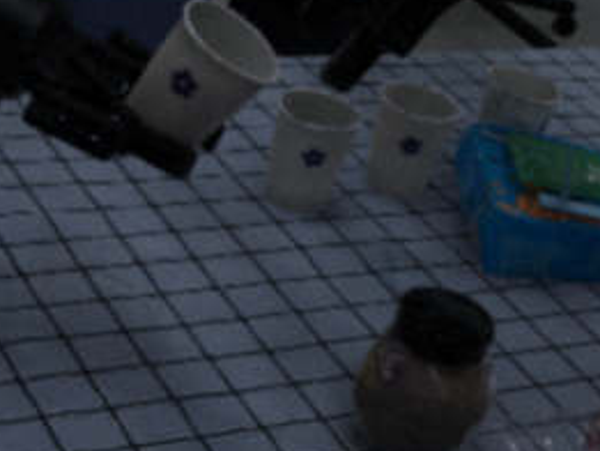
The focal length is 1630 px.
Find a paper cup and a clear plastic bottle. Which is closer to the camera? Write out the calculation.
Paper cup: pixel (516, 102), depth ≈ 145.4 cm
Clear plastic bottle: pixel (564, 447), depth ≈ 101.4 cm
Depths: 101.4 < 145.4
Closer to the camera: clear plastic bottle
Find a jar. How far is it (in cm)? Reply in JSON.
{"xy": [394, 378], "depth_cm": 103.5}
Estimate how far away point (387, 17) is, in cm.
97.5
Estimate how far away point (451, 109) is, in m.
1.406
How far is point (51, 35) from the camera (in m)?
1.038
